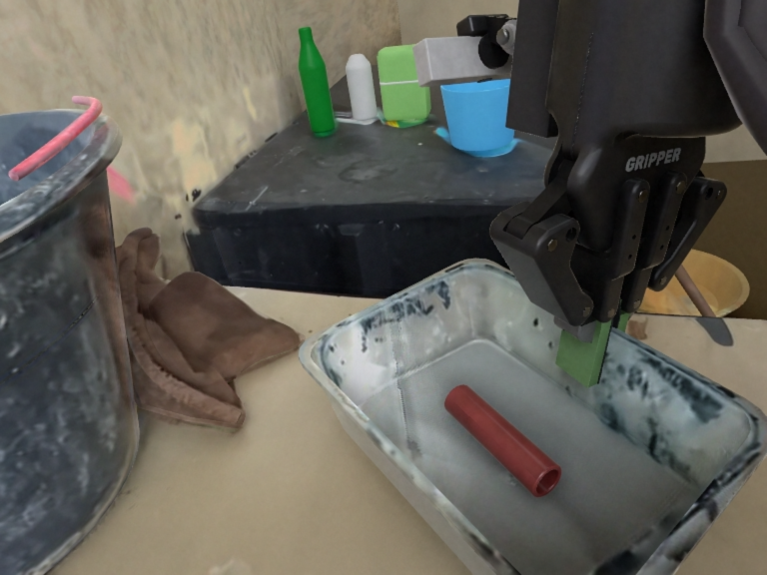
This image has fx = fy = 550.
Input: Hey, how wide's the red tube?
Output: That'd be about 1.7 cm.
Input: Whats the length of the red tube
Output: About 6.7 cm.
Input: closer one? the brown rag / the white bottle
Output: The brown rag is in front.
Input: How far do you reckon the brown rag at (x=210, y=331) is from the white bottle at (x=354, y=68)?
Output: About 79.1 cm.
